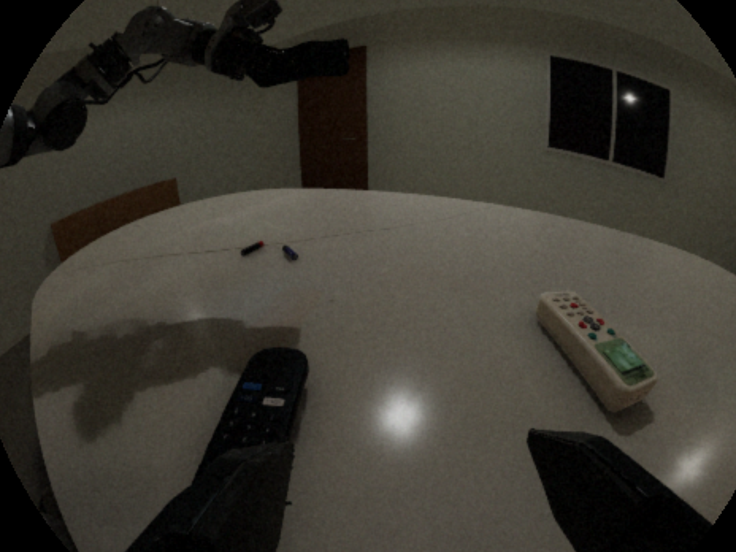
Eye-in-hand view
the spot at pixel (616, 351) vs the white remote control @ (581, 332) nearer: The spot at pixel (616, 351)
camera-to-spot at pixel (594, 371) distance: 5.8 in
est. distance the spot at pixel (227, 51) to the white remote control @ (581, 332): 16.8 in
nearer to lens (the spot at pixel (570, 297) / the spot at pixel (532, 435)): The spot at pixel (532, 435)
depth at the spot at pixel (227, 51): 8.3 in
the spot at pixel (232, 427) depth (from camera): 4.8 in
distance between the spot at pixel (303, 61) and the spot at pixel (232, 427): 12.6 in
